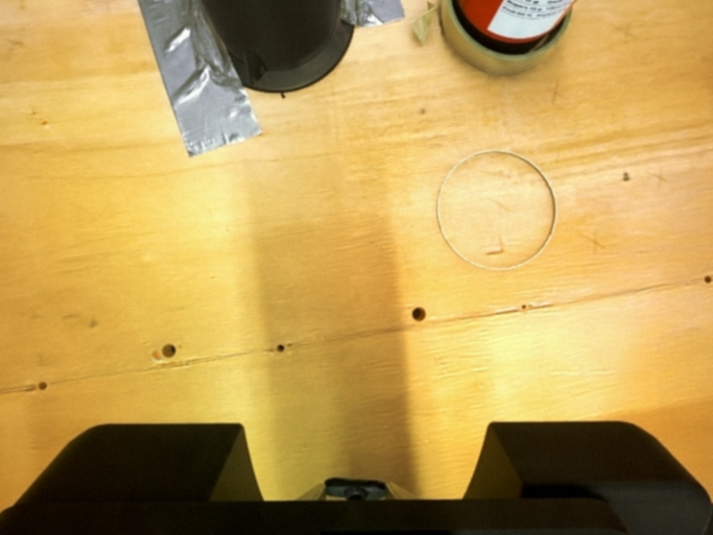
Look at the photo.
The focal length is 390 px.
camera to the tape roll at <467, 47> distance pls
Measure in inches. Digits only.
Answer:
9.8
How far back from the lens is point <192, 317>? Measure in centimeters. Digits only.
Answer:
24.9
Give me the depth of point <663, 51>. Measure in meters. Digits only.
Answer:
0.270
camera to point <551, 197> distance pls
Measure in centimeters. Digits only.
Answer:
26.2
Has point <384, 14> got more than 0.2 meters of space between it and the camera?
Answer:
Yes.
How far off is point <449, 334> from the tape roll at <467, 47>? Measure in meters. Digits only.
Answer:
0.182
